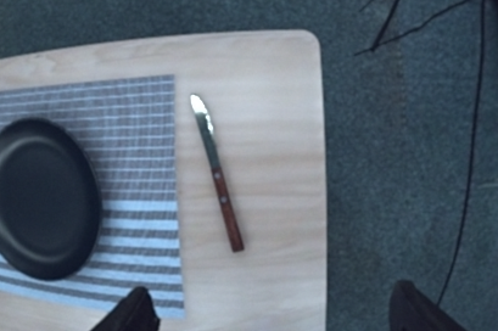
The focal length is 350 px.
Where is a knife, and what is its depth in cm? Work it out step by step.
Location: (203, 127)
Opposite edges: (195, 95), (239, 251)
Size in pixels = sqrt((239 - 195)**2 + (251 - 95)**2) = 162 px
True size ~ 18.4 cm
Distance from the camera = focal length * true size / size in pixels = 350 * 18.4 / 162 = 39.8 cm
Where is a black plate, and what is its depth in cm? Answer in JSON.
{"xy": [37, 158], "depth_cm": 38.1}
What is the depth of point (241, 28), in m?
1.079
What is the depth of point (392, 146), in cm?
105.2
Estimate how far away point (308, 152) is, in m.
0.390
